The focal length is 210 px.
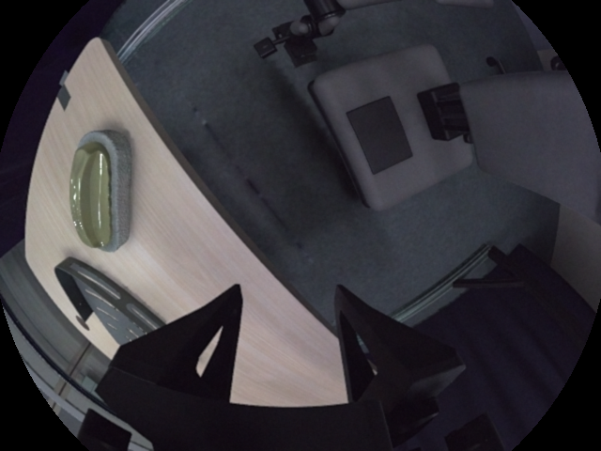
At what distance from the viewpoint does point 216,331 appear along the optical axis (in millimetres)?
71

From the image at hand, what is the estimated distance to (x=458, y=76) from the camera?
61.3 cm

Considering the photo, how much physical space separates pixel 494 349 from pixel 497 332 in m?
0.117

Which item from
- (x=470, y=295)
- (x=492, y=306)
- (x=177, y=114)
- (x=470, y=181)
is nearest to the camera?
(x=177, y=114)

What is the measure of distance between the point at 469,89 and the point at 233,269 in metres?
0.417

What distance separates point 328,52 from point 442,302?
1533mm

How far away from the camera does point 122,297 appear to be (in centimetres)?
21.1

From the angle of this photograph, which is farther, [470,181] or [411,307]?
[411,307]

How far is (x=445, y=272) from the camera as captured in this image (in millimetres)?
1034

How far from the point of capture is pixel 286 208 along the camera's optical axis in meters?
0.852

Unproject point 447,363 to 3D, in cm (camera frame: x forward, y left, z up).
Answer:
(3.7, -3.8, -3.5)

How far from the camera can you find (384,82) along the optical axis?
48.3 centimetres

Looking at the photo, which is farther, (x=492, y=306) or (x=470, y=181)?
(x=492, y=306)

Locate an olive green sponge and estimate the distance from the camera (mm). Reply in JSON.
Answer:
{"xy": [88, 186], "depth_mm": 125}

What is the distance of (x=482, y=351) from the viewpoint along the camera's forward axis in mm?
735

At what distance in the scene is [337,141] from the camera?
0.644 meters

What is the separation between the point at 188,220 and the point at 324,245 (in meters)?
0.777

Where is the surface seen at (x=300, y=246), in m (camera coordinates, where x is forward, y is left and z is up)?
(0.924, 0.002, -0.092)
